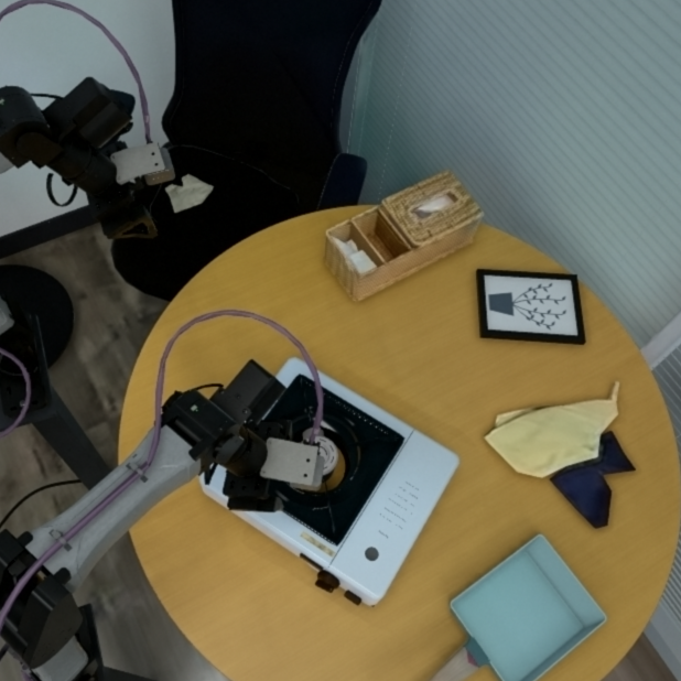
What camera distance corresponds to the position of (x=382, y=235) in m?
1.409

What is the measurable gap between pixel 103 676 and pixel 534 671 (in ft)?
2.135

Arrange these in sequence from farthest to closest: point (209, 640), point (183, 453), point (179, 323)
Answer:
1. point (179, 323)
2. point (209, 640)
3. point (183, 453)

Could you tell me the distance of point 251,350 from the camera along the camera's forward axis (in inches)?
51.35

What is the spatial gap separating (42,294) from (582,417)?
5.311 feet

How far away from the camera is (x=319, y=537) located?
1.071 meters

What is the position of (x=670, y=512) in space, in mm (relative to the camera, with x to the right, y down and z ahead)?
(578, 302, 1223)

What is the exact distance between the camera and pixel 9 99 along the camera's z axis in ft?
2.703

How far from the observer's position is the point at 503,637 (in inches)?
43.26

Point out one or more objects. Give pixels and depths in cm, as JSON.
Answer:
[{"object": "light blue square pan", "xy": [530, 591], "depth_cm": 113.6}, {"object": "white tissue", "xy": [353, 253], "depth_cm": 133.7}, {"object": "wicker tissue box", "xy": [435, 239], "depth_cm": 134.9}, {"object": "white portable stove", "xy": [413, 476], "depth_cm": 113.0}, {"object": "dark blue cloth", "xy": [592, 500], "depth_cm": 120.6}, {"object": "yellow cloth", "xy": [561, 436], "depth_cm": 125.0}]

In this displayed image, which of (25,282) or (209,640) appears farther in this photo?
(25,282)

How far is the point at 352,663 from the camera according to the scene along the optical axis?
3.493 feet

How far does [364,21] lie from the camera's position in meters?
1.682

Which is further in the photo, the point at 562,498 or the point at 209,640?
the point at 562,498

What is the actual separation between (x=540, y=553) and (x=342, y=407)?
406 mm

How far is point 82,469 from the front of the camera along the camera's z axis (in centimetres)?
166.6

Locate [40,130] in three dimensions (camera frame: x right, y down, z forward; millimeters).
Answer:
(-359, -251, 831)

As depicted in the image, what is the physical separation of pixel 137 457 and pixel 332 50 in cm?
136.1
